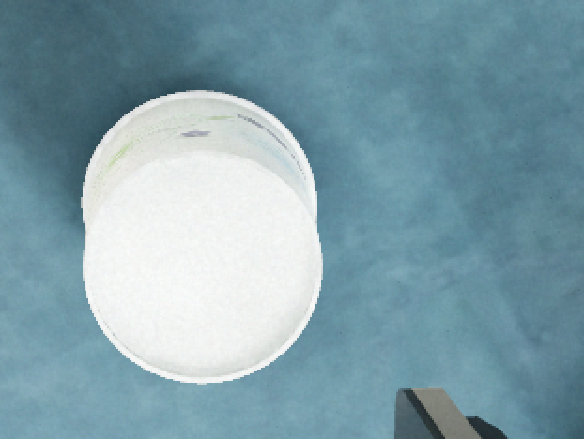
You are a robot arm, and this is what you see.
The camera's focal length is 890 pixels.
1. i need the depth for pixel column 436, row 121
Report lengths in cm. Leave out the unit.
28.2
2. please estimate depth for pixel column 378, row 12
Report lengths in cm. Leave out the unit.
27.4
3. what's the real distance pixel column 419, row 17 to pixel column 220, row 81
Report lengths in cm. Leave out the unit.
6.3
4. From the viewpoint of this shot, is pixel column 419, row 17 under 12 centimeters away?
No
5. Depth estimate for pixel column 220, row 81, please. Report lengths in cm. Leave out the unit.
27.2
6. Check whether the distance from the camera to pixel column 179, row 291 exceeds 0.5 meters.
No
